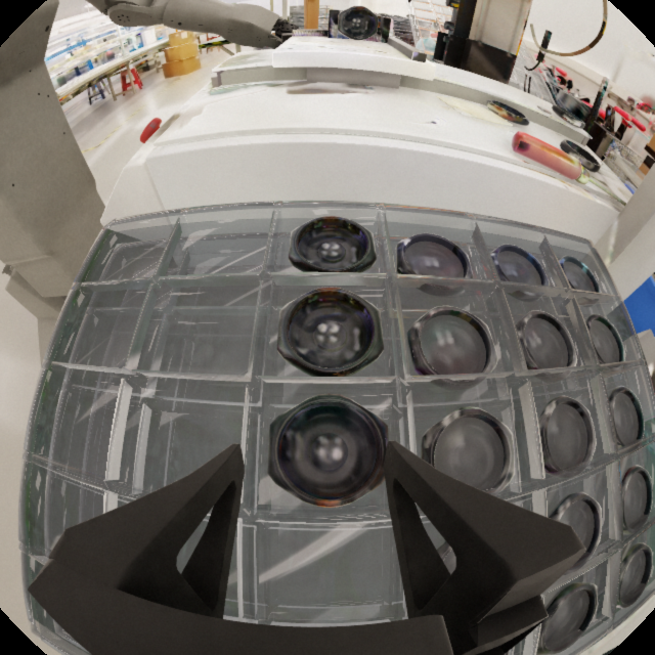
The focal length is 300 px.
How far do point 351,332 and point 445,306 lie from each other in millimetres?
58

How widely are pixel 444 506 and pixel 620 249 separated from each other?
0.29m

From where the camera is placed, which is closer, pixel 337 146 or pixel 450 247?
pixel 337 146

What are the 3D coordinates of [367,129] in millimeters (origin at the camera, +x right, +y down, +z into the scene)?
(27, -132, 167)

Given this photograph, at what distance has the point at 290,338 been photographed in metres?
0.15

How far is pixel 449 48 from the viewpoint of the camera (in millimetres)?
365

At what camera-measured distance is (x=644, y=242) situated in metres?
0.15

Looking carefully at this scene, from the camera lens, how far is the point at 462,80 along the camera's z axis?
0.762 feet

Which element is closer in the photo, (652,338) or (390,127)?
(390,127)

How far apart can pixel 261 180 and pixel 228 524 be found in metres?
0.19

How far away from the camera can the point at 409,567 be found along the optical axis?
0.07m

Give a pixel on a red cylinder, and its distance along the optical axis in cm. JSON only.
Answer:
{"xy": [543, 157], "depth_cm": 16.1}

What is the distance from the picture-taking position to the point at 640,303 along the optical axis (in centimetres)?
25.1

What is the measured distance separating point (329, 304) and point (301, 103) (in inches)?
6.76

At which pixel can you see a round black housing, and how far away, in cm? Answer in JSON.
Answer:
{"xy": [350, 24], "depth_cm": 22.9}

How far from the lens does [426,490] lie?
66 millimetres

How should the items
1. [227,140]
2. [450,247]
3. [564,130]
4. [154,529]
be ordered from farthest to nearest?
[564,130], [450,247], [227,140], [154,529]

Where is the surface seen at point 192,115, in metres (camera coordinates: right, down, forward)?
(-0.113, -0.179, 0.187)

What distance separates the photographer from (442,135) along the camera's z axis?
0.17 m
